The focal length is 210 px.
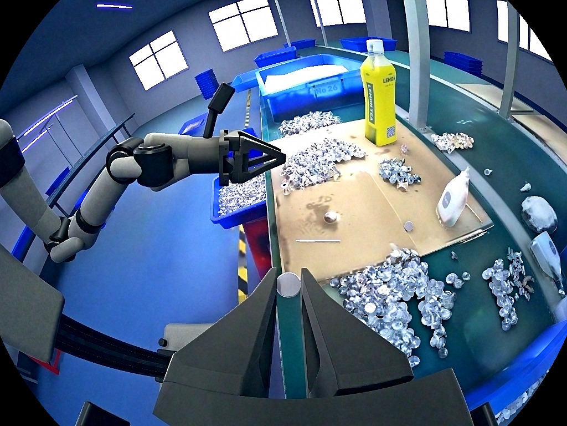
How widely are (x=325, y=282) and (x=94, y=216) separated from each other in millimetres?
393

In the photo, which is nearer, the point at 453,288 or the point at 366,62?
the point at 453,288

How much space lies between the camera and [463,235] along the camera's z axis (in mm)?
241

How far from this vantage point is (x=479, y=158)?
33.0cm

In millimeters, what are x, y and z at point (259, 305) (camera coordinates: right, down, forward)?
(-8, 32, 68)

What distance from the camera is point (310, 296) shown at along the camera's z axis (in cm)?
7.5

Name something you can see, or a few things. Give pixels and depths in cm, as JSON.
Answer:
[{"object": "yellow drink bottle", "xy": [371, 71], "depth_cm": 31.1}, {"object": "blue crate", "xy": [253, 213], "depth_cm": 76.3}]

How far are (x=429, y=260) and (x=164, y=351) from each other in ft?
3.234

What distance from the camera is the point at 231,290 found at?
1.134m

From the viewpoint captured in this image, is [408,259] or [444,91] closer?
[408,259]

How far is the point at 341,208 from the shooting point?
0.328 metres

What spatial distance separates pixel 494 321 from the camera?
0.151m

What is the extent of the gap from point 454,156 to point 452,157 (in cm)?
1.1

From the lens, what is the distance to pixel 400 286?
0.216 metres

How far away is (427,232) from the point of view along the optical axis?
26.6cm

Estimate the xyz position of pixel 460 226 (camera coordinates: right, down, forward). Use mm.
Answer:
(278, 20, 252)

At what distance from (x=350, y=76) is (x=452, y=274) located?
0.605 m

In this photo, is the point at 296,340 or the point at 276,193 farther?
the point at 276,193
